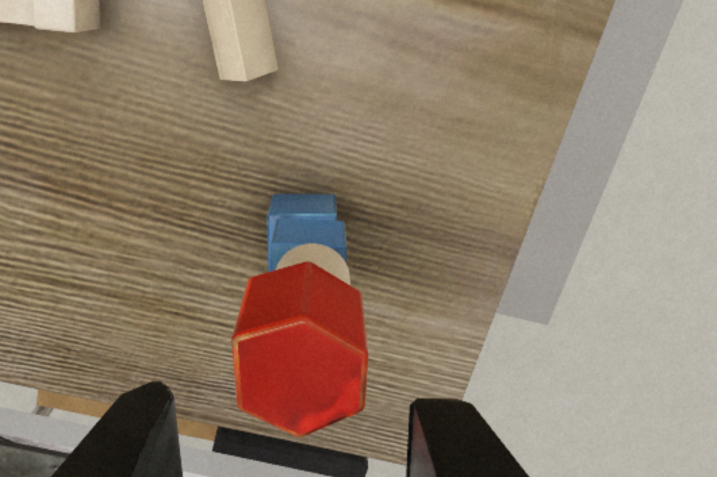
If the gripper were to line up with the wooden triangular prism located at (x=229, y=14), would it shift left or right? In this image, the wooden triangular prism located at (x=229, y=14) sits on the gripper's left.
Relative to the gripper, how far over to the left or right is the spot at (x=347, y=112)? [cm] The sideways correction needed to align the end effector with the spot at (x=347, y=112) is 1.4 cm to the right.
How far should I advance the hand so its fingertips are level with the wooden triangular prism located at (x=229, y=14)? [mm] Along the tool axis, the wooden triangular prism located at (x=229, y=14) sits beyond the tool tip by 151 mm.
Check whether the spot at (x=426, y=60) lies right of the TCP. yes
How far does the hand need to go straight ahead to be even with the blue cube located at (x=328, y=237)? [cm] The gripper's remaining advance to be level with the blue cube located at (x=328, y=237) is 12.0 cm.
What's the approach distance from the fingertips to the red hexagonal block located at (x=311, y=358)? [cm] Along where the gripper points, the separation between its tips and the red hexagonal block located at (x=311, y=358) is 4.0 cm.
